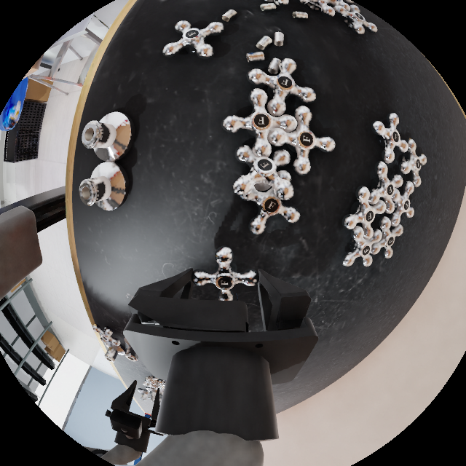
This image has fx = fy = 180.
### how much do i slide the jaws over and up or down so they're lined up on the round fitting at (110, 177)
[A] 0.12 metres left and 0.10 metres up
[B] 0.12 metres left and 0.10 metres down
[C] 0.12 metres right and 0.10 metres up
[D] 0.12 metres right and 0.10 metres down
A

